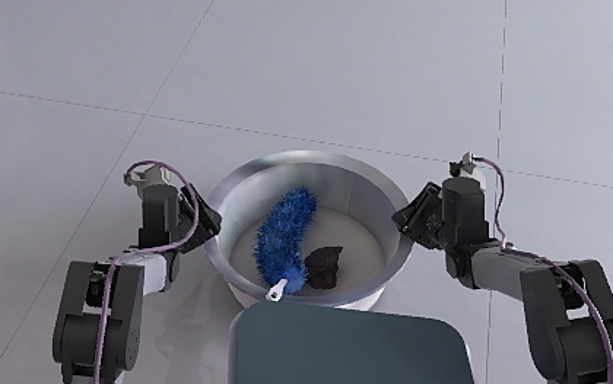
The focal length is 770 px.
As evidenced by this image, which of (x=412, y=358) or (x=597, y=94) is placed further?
(x=597, y=94)

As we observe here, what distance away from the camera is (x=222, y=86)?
1.856 meters

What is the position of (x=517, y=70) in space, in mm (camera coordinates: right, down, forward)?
(512, -298, 1922)

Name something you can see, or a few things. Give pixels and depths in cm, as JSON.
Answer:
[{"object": "blue feather duster", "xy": [289, 272], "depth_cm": 130.4}]

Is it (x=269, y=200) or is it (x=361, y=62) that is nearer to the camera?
(x=269, y=200)

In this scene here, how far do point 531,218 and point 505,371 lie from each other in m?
0.369

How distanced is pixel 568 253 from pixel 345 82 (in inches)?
26.14

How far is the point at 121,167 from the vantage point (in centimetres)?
164.1

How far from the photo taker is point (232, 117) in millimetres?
1771

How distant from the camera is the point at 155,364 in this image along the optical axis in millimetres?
1294

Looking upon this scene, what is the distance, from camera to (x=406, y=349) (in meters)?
0.975

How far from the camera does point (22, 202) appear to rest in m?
1.557

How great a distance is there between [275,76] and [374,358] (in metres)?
1.059

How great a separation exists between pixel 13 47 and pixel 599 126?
4.786 ft

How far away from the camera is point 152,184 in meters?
1.266

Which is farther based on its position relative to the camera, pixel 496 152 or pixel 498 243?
pixel 496 152

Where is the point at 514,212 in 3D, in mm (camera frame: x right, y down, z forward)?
(409, 39, 1574)

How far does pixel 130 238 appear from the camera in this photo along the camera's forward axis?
1493 mm
